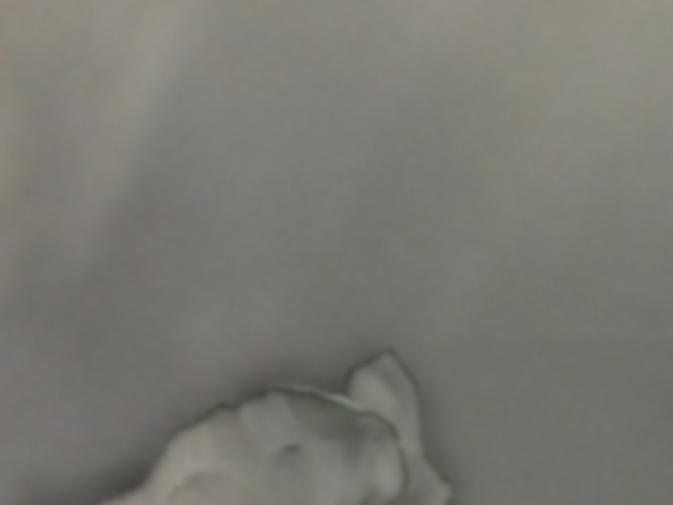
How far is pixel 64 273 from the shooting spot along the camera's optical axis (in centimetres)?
16.2

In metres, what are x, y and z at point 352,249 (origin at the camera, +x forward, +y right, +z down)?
(0.154, 0.005, 0.001)

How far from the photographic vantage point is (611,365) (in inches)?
5.50

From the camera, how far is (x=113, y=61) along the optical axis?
17.0 centimetres

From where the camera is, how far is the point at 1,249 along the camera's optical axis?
6.52 inches

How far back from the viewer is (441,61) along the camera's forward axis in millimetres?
159

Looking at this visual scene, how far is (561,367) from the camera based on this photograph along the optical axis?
14.1 cm

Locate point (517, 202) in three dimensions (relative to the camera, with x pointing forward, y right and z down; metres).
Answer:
(0.150, 0.043, -0.010)

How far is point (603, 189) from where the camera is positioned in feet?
0.48

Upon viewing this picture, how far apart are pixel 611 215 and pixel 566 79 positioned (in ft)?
0.11

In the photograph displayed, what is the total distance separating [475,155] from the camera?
154 millimetres

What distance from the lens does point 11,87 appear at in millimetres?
172

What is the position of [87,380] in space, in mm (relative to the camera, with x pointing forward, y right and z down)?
(157, -56, 32)
